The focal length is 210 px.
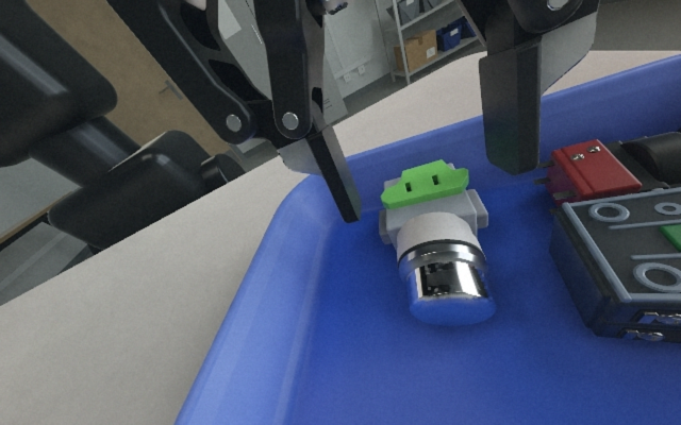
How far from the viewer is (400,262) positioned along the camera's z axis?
79 mm

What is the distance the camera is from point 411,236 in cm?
7.8

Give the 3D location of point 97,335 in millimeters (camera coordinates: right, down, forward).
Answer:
(-203, 103, 174)

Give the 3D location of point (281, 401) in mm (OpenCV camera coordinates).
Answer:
(-23, 73, 80)

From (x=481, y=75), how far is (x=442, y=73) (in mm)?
235

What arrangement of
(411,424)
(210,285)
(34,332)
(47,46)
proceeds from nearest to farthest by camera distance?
1. (411,424)
2. (210,285)
3. (34,332)
4. (47,46)

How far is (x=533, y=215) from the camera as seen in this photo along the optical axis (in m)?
0.094

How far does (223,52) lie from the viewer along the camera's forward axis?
0.075m

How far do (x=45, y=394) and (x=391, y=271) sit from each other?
26.2 cm

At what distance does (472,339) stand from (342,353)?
5.0 cm

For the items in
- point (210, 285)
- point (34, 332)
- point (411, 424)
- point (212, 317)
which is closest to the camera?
point (411, 424)

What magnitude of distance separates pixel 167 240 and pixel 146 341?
13.9 cm

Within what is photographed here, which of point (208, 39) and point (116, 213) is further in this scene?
point (116, 213)

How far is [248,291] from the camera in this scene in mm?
90

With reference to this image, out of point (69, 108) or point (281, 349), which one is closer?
point (281, 349)

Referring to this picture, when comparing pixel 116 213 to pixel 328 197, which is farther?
pixel 116 213

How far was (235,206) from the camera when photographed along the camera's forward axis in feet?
0.777

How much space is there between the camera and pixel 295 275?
10.9 centimetres

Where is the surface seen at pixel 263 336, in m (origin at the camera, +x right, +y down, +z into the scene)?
(-0.032, 0.051, 0.086)

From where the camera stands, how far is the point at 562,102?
3.69 inches

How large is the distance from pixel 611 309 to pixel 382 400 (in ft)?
0.226

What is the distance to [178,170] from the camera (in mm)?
389

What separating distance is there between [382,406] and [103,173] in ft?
1.794
